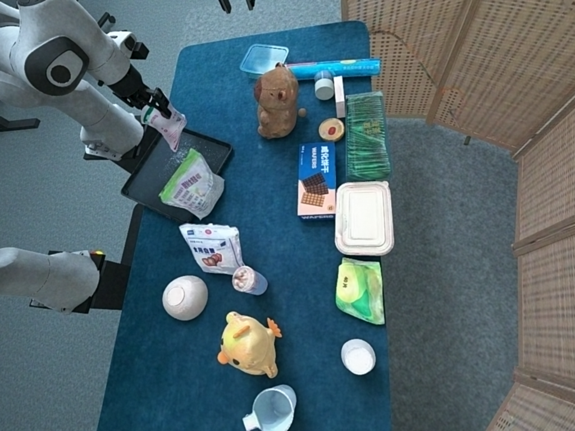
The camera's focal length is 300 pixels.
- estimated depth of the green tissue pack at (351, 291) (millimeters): 682
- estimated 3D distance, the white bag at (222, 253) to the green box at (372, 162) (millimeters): 429
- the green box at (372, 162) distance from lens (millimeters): 739
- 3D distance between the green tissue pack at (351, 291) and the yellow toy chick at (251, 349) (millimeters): 261
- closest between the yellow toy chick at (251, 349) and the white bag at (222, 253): yellow toy chick
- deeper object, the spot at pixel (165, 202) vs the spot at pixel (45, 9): spot at pixel (165, 202)
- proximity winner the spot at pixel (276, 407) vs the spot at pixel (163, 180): spot at pixel (276, 407)
